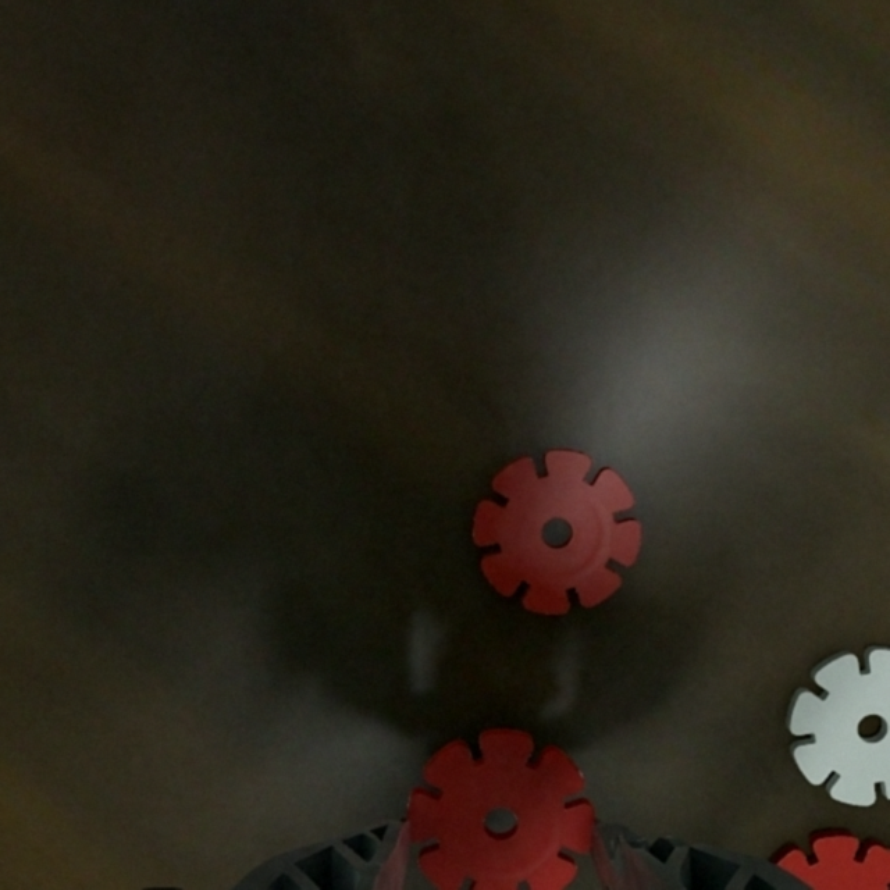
TCP correction for the white snowflake block at x=865, y=689: right 73 mm, then up 21 mm
